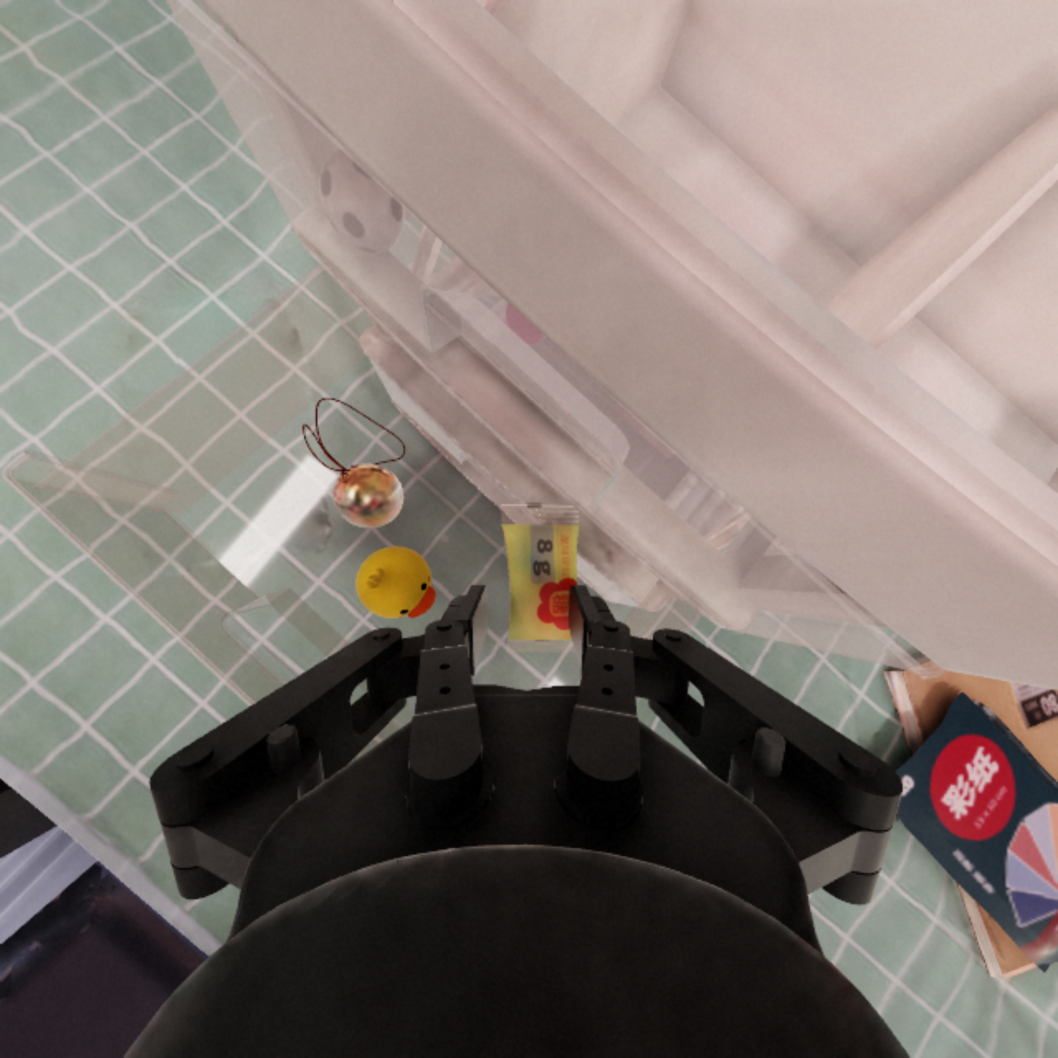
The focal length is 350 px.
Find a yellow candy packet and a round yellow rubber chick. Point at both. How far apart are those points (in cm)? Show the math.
Yellow candy packet: pixel (538, 564), depth: about 16.2 cm
Round yellow rubber chick: pixel (399, 587), depth: about 13.9 cm
Offset in the image plane: about 5.7 cm
Depth offset = 16.2 - 13.9 = 2.3 cm
Straight-line distance = sqrt(offset in the image plane^2 + depth offset^2) = sqrt(5.7^2 + 2.3^2) = 6.1 cm
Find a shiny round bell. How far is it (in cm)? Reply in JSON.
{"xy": [359, 501], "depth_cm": 14.6}
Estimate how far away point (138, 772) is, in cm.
20.5
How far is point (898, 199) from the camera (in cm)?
6.4
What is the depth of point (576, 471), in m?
0.12
